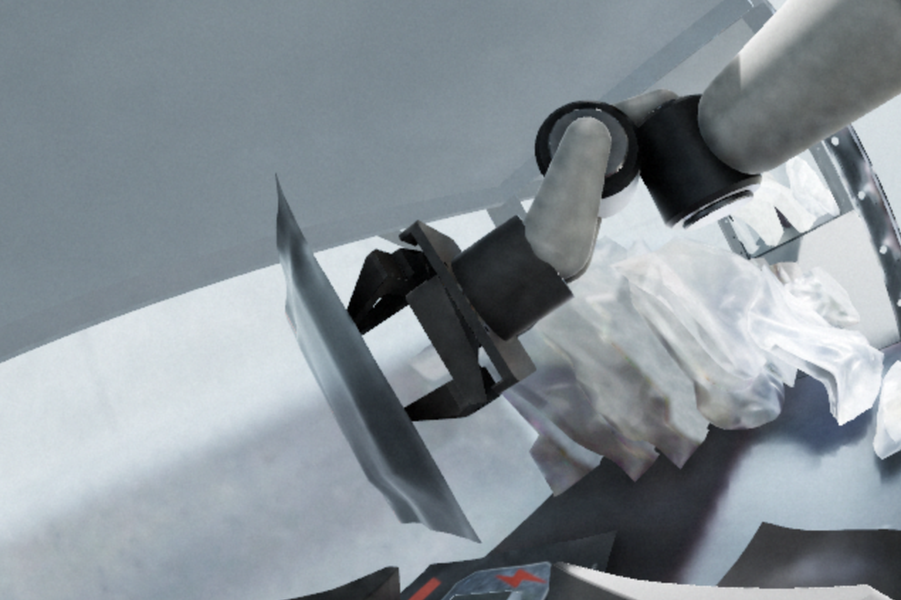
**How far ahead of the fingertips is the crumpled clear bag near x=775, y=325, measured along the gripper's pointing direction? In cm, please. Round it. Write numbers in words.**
Twenty-four centimetres

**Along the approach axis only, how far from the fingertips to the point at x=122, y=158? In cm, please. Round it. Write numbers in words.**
Nine centimetres

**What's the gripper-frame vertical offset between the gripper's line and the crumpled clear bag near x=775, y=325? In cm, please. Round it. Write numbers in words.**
Up by seven centimetres

